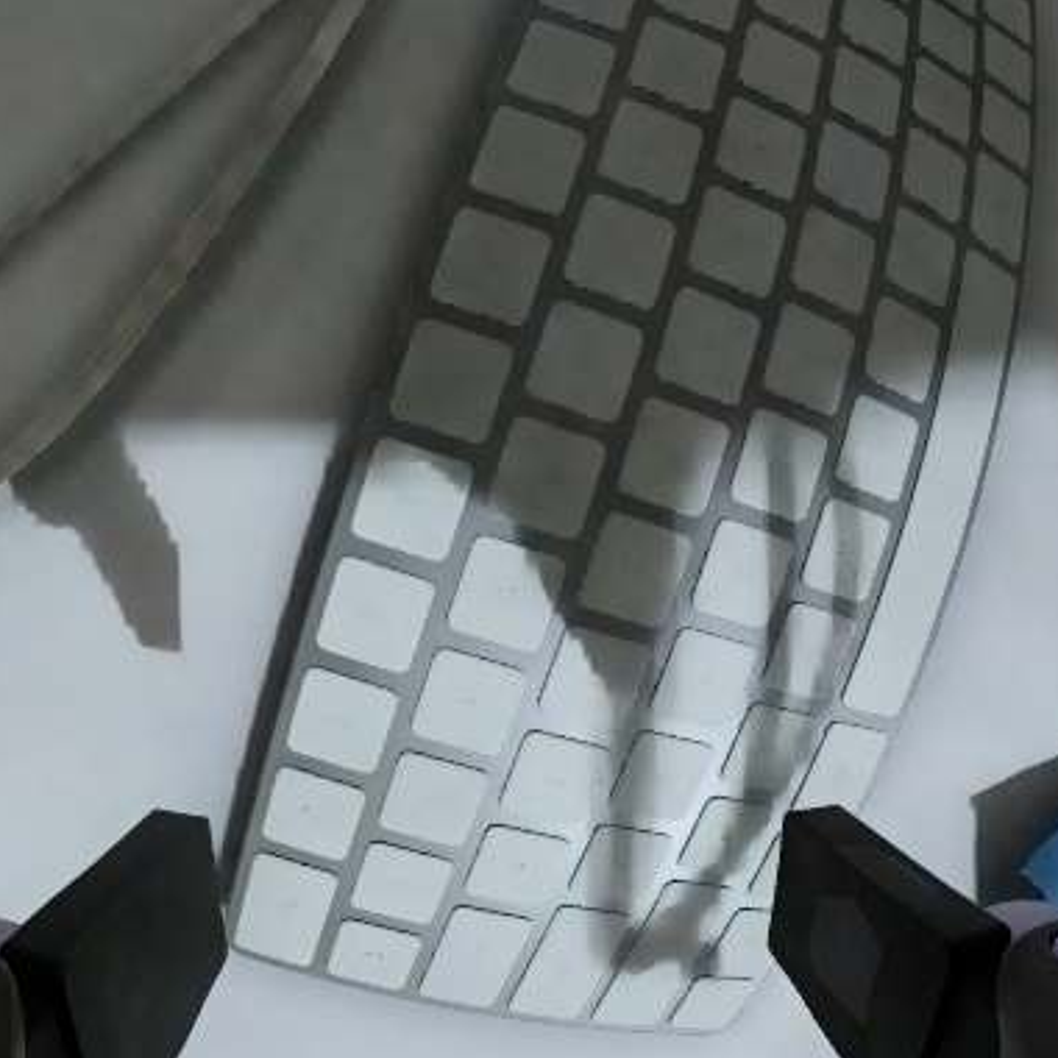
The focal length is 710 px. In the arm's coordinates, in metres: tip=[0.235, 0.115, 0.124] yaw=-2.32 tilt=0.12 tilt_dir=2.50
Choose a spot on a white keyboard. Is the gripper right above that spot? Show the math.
White keyboard: at (569, 767)
Going straight down, the gripper lands at: (492, 781)
Offset right in the picture ≈ 0.012 m
Offset up in the picture ≈ 0.003 m
Picture right, in the arm's axes = (cos(yaw), sin(yaw)) = (cos(-2.32), sin(-2.32)) = (-0.681, -0.732)
Picture up, in the arm's axes = (-sin(yaw), cos(yaw)) = (0.732, -0.681)
Move = offset right × picture right + offset up × picture up = 0.012 × (-0.681, -0.732) + 0.003 × (0.732, -0.681) = (-0.006, -0.011) m
Goal = tip + move = (0.235, 0.115) + (-0.006, -0.011) = (0.229, 0.104) m
Distance to move = √((-0.006)² + (-0.011)²) = 0.013 m
Lined up (within 0.02 m)? 0.013 < 0.02, so yes
